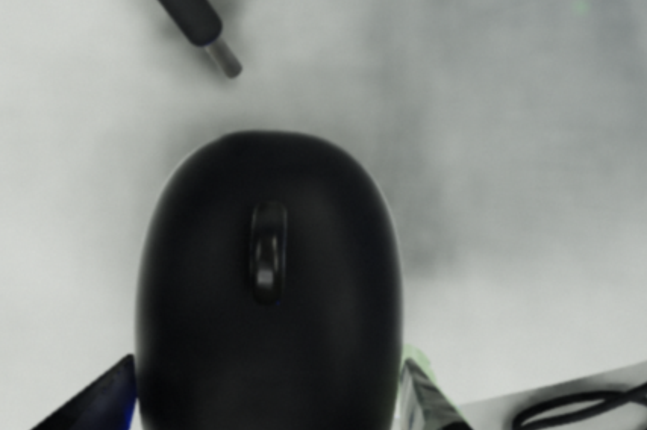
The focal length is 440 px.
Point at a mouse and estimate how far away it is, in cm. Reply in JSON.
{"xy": [238, 336], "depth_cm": 8.1}
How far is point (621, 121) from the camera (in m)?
0.120
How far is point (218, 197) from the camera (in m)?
0.083
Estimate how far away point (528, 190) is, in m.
0.126
